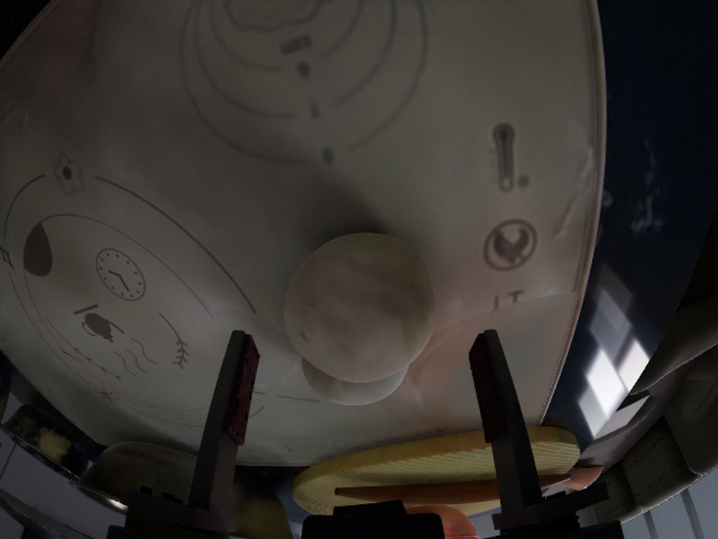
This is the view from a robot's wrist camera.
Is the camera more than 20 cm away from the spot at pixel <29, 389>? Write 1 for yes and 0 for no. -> 1
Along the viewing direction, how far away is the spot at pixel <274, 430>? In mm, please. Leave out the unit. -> 262
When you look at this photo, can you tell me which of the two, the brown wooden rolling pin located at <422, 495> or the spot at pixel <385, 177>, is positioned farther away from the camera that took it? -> brown wooden rolling pin located at <422, 495>
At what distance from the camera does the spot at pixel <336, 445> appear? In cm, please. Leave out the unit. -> 27.6
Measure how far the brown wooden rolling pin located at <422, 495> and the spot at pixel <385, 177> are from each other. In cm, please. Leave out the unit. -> 31.6
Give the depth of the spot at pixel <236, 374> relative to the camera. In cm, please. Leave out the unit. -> 10.4
